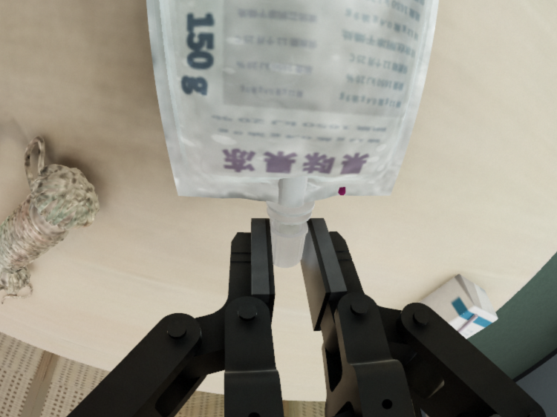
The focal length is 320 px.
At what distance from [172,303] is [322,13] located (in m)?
0.253

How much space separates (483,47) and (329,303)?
15.4 centimetres

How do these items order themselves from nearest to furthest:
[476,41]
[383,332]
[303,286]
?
[383,332] → [476,41] → [303,286]

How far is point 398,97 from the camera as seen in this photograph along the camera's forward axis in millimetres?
84

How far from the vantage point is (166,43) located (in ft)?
0.238

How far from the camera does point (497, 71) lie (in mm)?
142

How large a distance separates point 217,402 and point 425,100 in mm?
1156

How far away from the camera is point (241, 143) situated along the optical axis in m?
0.084

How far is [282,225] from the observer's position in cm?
11.1

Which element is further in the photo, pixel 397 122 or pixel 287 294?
pixel 287 294

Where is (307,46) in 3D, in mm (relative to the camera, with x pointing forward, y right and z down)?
(65, 7, -36)

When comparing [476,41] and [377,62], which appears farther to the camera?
[476,41]

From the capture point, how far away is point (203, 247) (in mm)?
213

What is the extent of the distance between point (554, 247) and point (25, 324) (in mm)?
629

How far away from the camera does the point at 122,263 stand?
0.728ft

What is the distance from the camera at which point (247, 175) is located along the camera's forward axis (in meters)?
0.098

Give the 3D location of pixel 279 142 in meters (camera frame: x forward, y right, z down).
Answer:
(0.083, 0.000, -0.017)

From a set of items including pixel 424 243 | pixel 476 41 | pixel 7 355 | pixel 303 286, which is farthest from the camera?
pixel 7 355

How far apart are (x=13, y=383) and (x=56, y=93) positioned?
1207mm

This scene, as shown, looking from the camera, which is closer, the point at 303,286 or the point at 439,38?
the point at 439,38

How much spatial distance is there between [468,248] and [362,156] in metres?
0.200

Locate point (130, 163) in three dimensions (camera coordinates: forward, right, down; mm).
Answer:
(167, -84, -25)

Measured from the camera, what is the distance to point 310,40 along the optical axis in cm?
6.4
